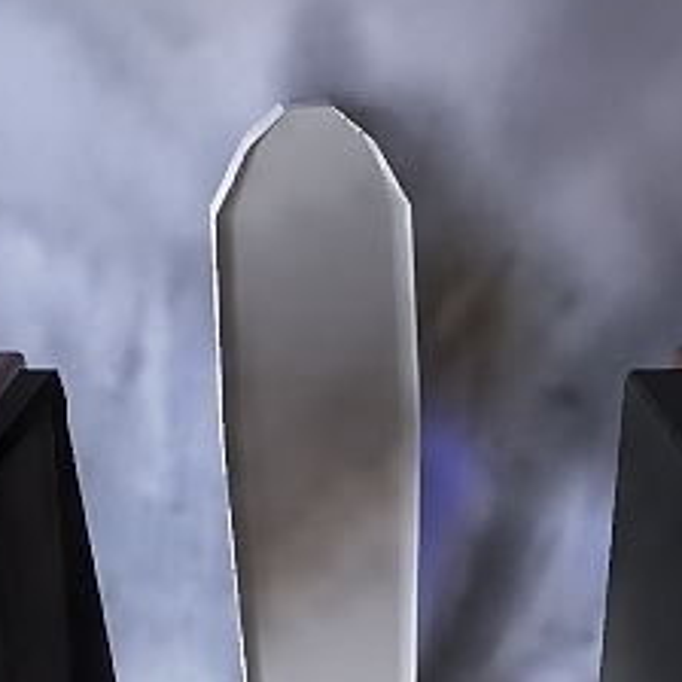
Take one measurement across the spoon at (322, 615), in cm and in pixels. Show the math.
Real size ≈ 1.2 cm
Edge pixels: (237, 619), (416, 612)
Size in pixels = √((416 - 237)² + (619 - 612)²) = 179 px
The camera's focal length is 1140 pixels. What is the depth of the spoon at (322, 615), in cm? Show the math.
Distance = focal length × real size / size in pixels = 1140 × 1.2 / 179 = 7.6 cm
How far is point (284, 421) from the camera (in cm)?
7.2
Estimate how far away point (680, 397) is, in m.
0.057
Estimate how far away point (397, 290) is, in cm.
7.2
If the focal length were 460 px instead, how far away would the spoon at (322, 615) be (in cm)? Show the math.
Distance = focal length × real size / size in pixels = 460 × 1.2 / 179 = 3.1 cm
